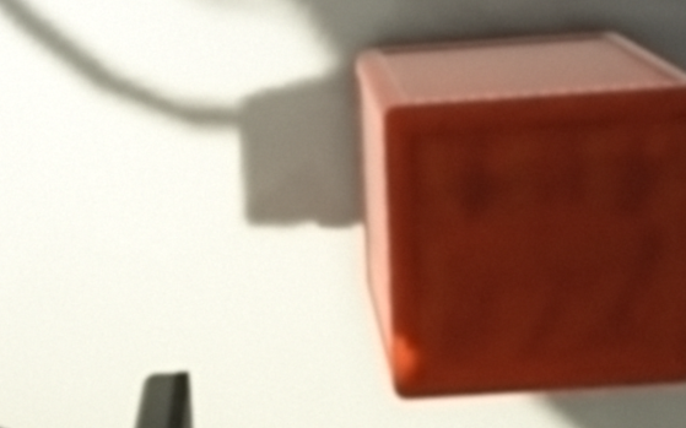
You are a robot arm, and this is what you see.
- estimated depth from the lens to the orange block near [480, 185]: 19 cm
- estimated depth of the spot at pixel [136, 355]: 26 cm
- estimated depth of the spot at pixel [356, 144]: 25 cm
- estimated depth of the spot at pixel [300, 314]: 26 cm
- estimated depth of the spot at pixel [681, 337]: 21 cm
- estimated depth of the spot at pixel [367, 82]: 22 cm
